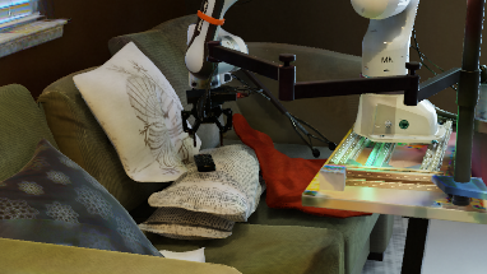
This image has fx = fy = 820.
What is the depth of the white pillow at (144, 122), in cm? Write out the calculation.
Physical size ≈ 39.6 cm
Endpoints: (108, 60), (177, 178)
Size in pixels = √((177 − 108)² + (178 − 60)²) = 137 px
Depth = focal length × physical size / size in pixels = 820 × 39.6 / 137 = 237.0 cm
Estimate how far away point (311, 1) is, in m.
3.680
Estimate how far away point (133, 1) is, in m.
3.314
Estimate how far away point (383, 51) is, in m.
1.882
